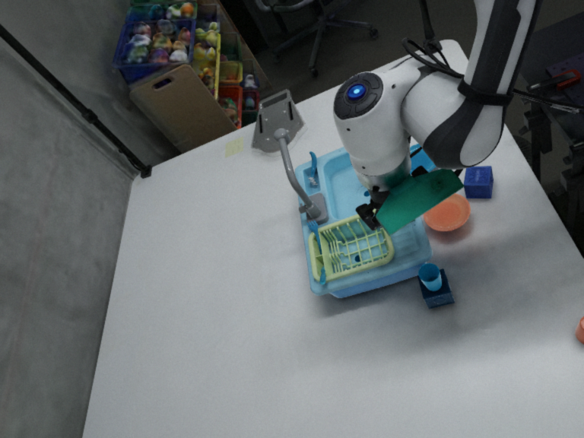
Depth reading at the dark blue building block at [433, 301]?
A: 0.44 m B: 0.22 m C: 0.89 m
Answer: C
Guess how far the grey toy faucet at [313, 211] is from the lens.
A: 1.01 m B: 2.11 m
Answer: A
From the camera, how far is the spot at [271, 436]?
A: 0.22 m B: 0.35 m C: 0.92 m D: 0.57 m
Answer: C
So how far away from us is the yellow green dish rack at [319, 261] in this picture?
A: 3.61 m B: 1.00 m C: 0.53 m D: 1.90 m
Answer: B
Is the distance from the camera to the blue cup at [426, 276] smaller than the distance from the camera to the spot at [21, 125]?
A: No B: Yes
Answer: B
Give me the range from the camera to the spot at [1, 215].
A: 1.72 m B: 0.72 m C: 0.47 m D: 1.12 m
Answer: D
